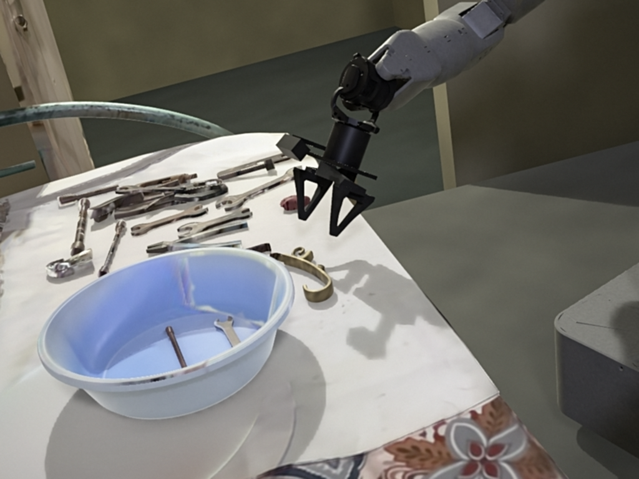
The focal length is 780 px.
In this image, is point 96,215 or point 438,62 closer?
point 438,62

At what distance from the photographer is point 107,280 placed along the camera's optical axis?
1.083 metres

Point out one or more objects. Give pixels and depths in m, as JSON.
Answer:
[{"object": "brass hook", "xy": [327, 290], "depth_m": 1.086}, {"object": "steel spanner", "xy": [224, 220], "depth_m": 1.363}, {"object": "light blue basin", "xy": [86, 344], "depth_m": 1.030}, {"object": "rusty brown spanner", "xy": [191, 213], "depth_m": 1.413}, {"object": "thin metal socket rod", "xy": [121, 224], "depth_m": 1.402}]

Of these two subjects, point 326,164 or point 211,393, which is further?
point 326,164

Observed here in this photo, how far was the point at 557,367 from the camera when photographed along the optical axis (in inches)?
56.22

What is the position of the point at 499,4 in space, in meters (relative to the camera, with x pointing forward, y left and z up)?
(1.407, -0.323, 0.423)

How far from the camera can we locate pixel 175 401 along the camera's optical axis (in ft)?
2.908

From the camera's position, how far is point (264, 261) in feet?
3.459

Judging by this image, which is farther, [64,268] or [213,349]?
[64,268]

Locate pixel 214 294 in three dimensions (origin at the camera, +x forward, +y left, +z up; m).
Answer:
(1.111, 0.148, -0.078)

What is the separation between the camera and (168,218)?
1.412m

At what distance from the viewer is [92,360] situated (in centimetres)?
102.7

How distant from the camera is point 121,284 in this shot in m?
1.093

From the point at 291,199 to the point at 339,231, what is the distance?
251mm

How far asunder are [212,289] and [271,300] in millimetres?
117

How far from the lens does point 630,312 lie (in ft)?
4.554

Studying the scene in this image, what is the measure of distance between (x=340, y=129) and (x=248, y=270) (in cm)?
24.1

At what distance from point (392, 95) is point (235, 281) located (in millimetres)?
348
